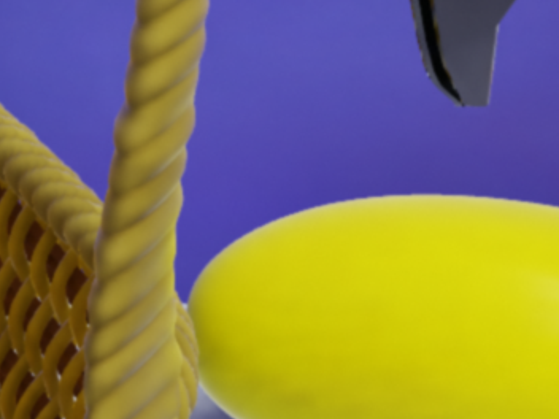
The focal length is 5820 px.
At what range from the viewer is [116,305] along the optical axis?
903 millimetres

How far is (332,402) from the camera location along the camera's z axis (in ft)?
3.40

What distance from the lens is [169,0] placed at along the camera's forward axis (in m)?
0.89

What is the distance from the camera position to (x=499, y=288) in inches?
40.49

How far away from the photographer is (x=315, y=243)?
3.428ft

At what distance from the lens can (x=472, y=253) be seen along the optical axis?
3.392 feet

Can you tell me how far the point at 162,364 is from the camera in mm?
924

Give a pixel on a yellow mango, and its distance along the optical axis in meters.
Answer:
(459, 389), 1.028 meters

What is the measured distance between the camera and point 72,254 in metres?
0.99
